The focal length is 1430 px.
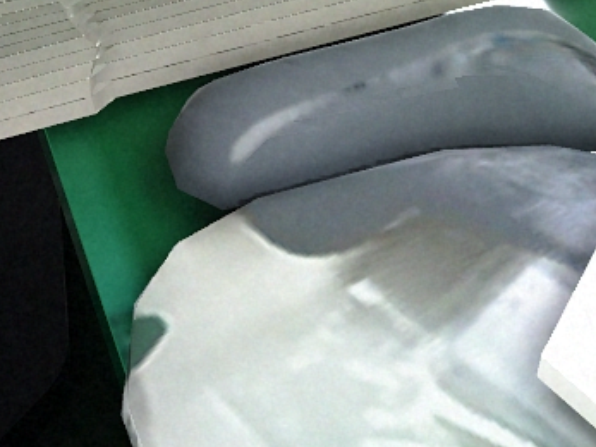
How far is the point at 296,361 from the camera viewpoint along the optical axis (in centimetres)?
36.4

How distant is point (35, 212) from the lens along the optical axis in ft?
4.510

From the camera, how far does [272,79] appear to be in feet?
1.364

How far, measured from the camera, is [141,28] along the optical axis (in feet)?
1.429

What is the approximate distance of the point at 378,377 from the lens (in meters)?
0.357

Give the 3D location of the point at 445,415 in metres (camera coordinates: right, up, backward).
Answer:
(0.036, -0.046, -0.349)

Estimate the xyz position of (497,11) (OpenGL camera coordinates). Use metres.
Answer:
(0.061, 0.065, -0.431)

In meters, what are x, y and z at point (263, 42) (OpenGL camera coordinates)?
(-0.011, 0.057, -0.453)

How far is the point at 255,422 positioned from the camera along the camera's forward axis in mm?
353

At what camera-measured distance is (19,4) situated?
39.7cm

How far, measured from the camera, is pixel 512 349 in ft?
1.182

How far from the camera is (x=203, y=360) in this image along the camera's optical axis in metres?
0.368
